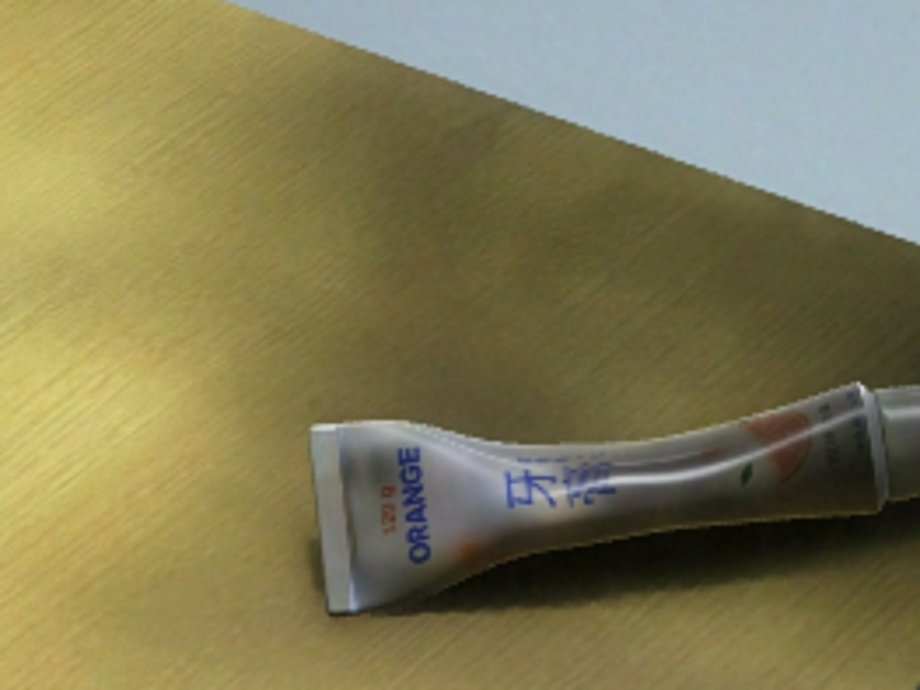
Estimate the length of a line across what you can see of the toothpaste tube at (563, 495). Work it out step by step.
True size ≈ 14.6 cm
Edges: (318, 521), (884, 462)
Size in pixels = √((884 - 318)² + (521 - 462)²) = 569 px
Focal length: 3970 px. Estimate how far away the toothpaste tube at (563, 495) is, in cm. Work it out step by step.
Distance = focal length · true size / size in pixels = 3970 · 14.6 / 569 = 101.9 cm
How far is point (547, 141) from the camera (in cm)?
118.0
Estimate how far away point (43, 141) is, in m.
1.194
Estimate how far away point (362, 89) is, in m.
1.207
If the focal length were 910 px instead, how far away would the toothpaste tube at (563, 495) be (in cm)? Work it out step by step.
Distance = focal length · true size / size in pixels = 910 · 14.6 / 569 = 23.3 cm
